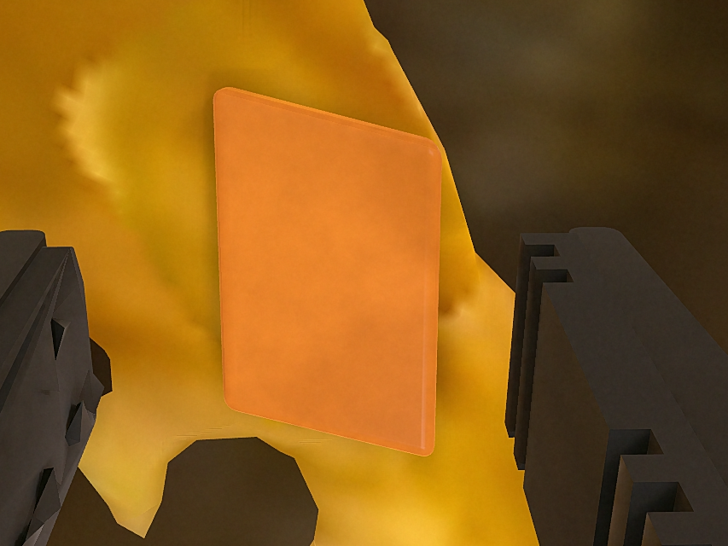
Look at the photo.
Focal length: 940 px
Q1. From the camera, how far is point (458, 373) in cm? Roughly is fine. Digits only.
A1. 10

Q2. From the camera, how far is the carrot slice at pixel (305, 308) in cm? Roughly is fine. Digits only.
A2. 8

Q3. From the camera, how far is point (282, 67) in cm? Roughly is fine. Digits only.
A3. 8

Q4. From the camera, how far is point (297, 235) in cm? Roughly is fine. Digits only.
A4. 8

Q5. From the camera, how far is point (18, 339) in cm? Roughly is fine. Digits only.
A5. 5

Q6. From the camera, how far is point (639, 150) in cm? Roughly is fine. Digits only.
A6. 11

